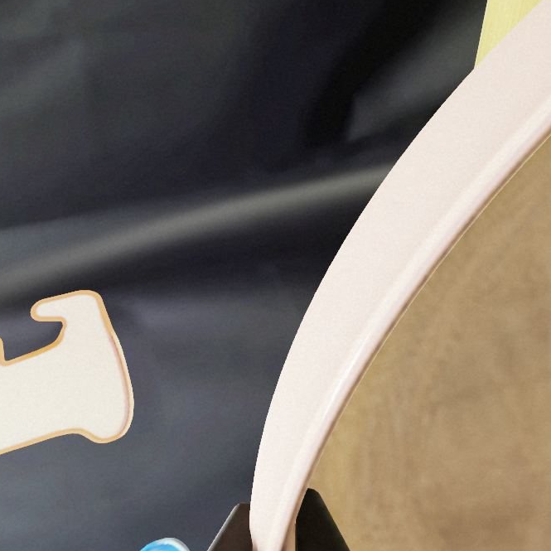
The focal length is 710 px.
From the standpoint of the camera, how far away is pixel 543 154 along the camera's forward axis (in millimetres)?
98

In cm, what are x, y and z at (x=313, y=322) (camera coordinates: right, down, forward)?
(0.4, 0.5, 8.2)

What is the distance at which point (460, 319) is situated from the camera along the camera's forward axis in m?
0.112

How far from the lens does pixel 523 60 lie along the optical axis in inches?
2.67

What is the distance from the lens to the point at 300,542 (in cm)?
8.7

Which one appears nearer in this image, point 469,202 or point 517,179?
point 469,202

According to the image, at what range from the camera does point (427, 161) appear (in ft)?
0.237

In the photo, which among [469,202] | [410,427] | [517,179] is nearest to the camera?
[469,202]

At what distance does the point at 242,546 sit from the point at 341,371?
3.4 cm

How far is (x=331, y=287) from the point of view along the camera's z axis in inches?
3.19

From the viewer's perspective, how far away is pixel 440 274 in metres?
0.105

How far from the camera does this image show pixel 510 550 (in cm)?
15.3

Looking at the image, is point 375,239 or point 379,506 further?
point 379,506

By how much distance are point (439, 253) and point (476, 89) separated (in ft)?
0.062

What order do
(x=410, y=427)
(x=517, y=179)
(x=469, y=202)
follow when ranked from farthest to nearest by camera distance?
1. (x=410, y=427)
2. (x=517, y=179)
3. (x=469, y=202)

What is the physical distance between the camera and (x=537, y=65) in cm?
6.5

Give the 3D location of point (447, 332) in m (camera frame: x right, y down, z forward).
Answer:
(0.027, 0.009, 0.113)

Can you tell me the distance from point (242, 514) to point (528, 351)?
0.181 feet

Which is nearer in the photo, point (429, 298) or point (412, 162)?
point (412, 162)

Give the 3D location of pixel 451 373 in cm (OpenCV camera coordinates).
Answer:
(2.9, 1.6, 11.8)

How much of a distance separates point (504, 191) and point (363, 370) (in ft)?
0.141

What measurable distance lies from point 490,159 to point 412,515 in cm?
9.2

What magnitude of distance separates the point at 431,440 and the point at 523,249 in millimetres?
39
